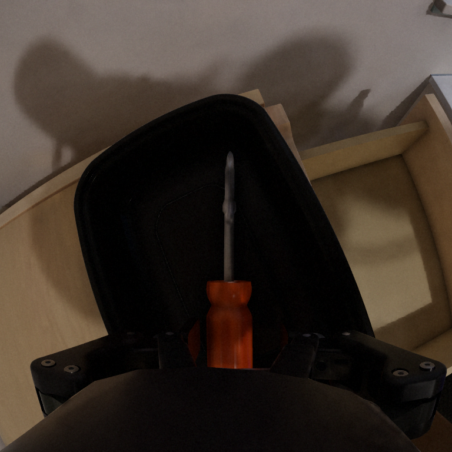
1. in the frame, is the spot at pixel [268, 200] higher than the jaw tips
yes
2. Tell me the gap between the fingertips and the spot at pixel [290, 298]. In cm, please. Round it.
4 centimeters
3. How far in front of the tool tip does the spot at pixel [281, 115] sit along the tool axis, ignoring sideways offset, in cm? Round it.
4 centimeters
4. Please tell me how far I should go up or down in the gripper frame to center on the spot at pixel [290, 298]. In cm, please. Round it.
up: 2 centimeters
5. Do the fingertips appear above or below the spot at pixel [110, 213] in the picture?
below
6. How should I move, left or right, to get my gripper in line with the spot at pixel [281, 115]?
right
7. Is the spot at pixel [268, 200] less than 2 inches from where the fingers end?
no
